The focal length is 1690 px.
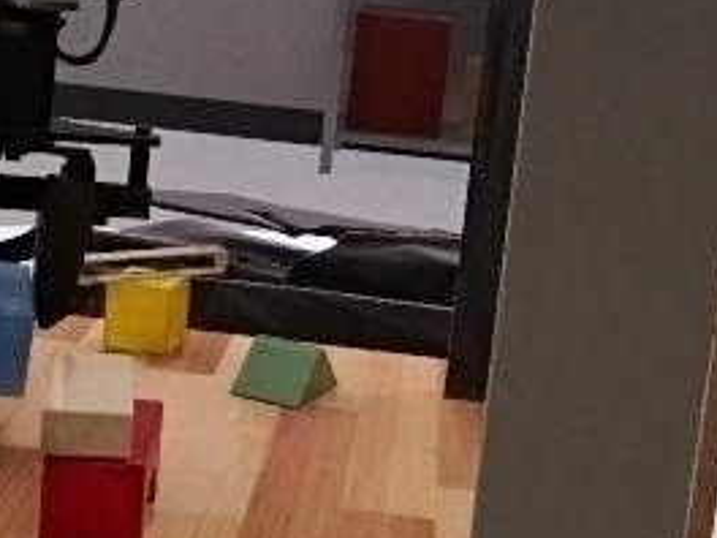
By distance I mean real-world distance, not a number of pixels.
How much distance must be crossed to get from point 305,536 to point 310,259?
332 mm

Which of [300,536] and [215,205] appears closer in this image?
[300,536]

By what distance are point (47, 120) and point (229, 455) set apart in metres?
0.134

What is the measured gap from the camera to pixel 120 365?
0.518 metres

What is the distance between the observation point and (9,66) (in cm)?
53.0

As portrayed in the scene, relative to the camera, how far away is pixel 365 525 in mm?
537

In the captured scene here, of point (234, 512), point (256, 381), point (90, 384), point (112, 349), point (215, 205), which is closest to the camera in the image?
point (90, 384)

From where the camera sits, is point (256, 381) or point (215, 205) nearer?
point (256, 381)

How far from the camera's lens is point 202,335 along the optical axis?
732 millimetres

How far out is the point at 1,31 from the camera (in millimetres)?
527

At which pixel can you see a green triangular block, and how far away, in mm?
(289, 376), 651 mm

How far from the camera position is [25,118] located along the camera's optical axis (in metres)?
0.535

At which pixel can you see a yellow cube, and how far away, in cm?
[156,302], 68.6 cm

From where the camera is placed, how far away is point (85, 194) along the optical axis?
1.778 feet

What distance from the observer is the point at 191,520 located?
0.526 meters

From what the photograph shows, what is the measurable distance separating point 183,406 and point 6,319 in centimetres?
11.7

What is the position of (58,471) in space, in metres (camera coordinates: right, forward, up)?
(-0.084, 0.474, -0.056)

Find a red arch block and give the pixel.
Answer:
(93, 493)

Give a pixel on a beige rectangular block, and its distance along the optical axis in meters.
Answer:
(90, 417), 0.472 meters

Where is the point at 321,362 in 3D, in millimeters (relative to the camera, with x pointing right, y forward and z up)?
(-14, 656, -36)
